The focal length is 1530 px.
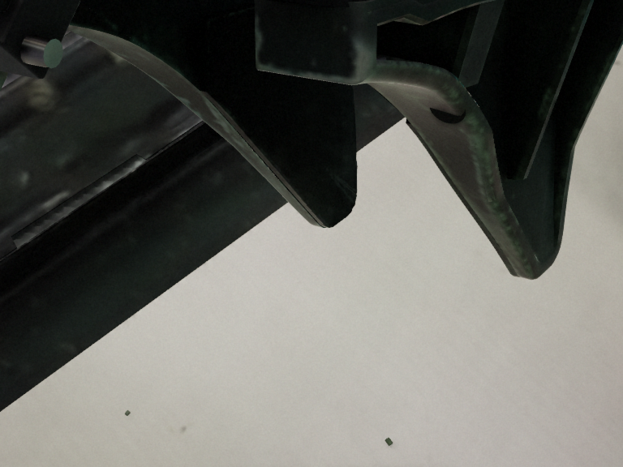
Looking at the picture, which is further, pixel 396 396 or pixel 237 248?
pixel 237 248

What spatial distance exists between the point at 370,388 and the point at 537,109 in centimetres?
19.8

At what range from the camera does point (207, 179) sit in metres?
0.547

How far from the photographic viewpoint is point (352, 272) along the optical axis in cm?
51.2

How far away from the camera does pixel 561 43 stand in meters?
0.299

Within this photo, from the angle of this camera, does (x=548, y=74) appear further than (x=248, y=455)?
No

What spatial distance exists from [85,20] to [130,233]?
24.5cm

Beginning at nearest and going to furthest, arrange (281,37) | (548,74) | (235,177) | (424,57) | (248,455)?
(281,37)
(424,57)
(548,74)
(248,455)
(235,177)

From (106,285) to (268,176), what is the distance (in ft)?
0.602

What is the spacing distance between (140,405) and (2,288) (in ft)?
0.241

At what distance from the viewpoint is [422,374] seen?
1.609 feet

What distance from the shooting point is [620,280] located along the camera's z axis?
509 mm

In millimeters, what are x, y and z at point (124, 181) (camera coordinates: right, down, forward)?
(-65, -18, 532)

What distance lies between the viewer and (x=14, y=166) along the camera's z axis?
0.533 metres

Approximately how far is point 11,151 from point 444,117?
0.290m

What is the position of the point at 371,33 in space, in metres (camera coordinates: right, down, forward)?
(0.009, -0.031, 0.234)

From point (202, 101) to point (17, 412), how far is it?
0.191 m

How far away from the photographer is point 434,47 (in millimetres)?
265

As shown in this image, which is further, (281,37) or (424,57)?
(424,57)

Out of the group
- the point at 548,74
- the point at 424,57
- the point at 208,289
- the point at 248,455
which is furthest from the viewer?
the point at 208,289

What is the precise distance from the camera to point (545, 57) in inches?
11.89

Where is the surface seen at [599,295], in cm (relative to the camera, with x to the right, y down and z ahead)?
(9.5, 2.1, 50.6)

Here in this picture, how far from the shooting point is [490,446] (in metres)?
0.477
